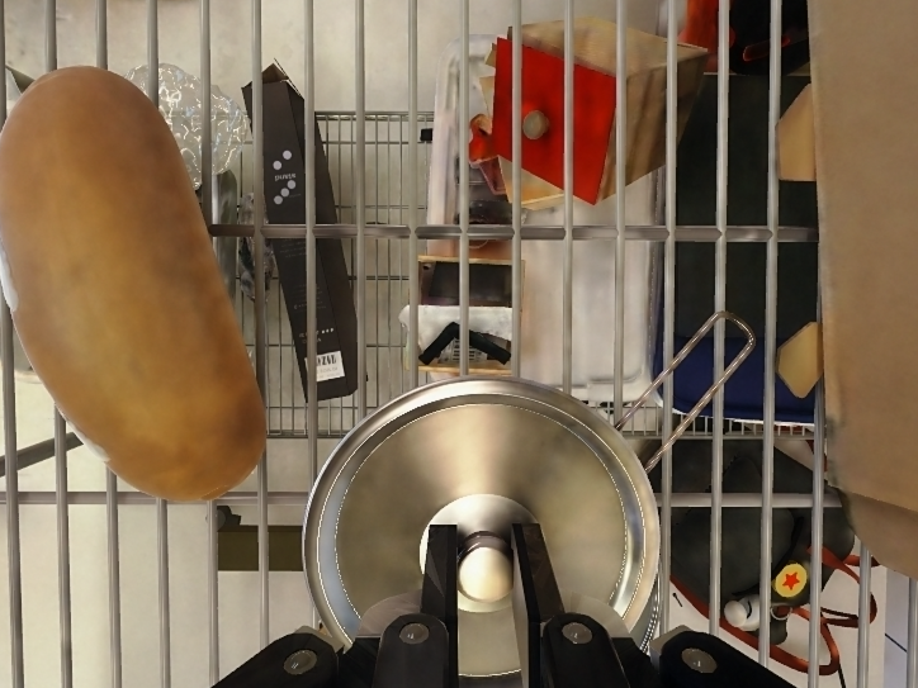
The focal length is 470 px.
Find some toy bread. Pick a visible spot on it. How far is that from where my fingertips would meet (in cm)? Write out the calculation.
Where the fingertips would meet: at (484, 560), depth ≈ 12.7 cm
Toy bread: at (93, 266), depth ≈ 12.1 cm
Forward = object depth - fingertip depth = 12.1 - 12.7 = -0.6 cm
Right of the fingertips ≈ -10.1 cm
Down from the fingertips ≈ -7.9 cm
Total distance = sqrt(forward^2 + right^2 + down^2) = sqrt((-0.6)^2 + (-10.1)^2 + (-7.9)^2) = 12.8 cm
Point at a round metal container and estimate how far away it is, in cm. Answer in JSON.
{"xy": [639, 403], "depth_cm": 15.7}
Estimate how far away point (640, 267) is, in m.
0.611
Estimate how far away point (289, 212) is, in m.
0.650
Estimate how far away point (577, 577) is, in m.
0.132
